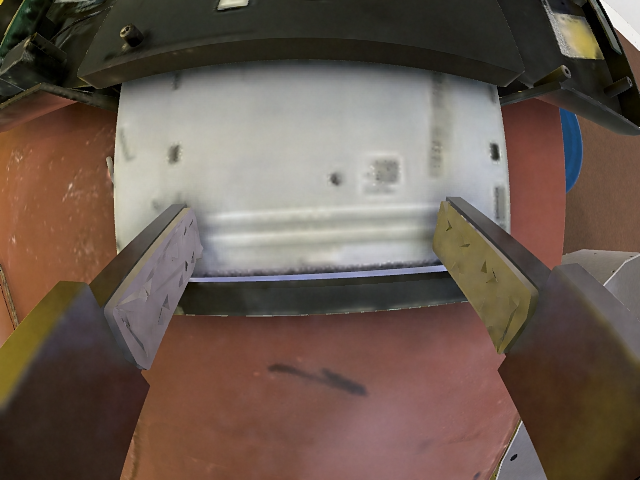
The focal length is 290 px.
1. For point (401, 403) and point (578, 234), which is farther from the camera?
Point (578, 234).
2. What depth does the camera see point (460, 370) at (metres)?
Roughly 0.100 metres.
3. What distance separates point (578, 234) from point (271, 194) (metres)?
Roughly 0.923 metres.
4. depth of point (68, 126)
Report lengths in metres.
Roughly 0.095 metres.
5. How far does point (490, 131) lie from the point of view of this shot (metres)?
Roughly 0.075 metres.
6. Is point (271, 194) out past 0.1 metres from the camera? Return a boolean.
False
7. For this image, determine the depth of point (278, 441). Report lengths in metres.
Roughly 0.099 metres.
8. Based on this photo, what's the distance between point (490, 131) and point (68, 126) (metres)?
Roughly 0.182 metres.
